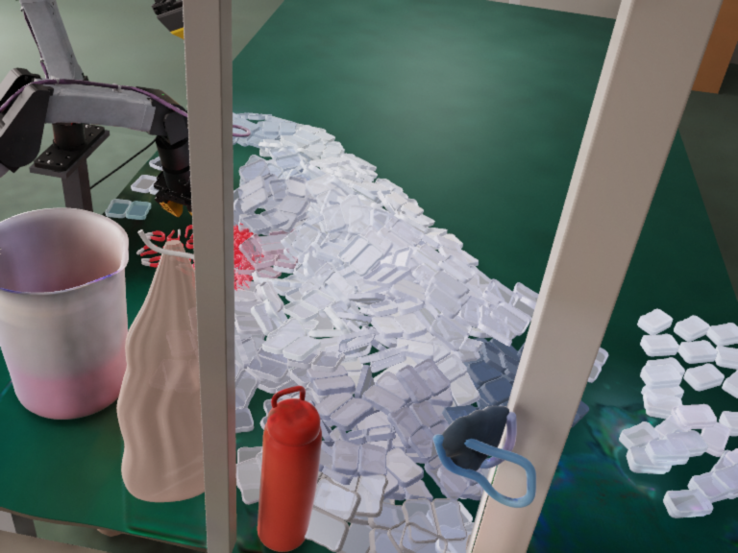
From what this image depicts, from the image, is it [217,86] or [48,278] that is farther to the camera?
[48,278]

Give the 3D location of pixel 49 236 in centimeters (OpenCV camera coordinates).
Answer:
(-45.0, -5.6, 112.8)

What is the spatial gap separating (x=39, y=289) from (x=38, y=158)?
59.5 centimetres

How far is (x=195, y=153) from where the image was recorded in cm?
66.2

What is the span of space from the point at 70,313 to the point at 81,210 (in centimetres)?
17.9

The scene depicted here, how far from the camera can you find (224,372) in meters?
0.803

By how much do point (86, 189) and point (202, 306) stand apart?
1.158 meters

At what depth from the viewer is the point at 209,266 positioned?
2.390 ft

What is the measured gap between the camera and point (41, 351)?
1.037m

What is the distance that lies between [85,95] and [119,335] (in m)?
0.383

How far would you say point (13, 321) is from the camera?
1005 millimetres

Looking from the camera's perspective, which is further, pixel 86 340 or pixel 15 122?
pixel 15 122

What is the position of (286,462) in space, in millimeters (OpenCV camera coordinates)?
(-92, 208, 897)

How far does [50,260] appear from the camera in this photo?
1150mm

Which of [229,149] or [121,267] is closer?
[229,149]

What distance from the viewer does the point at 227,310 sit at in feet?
2.499

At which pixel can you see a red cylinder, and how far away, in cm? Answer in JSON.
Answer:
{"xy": [287, 450], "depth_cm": 88.8}

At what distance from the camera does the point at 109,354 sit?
1.100m
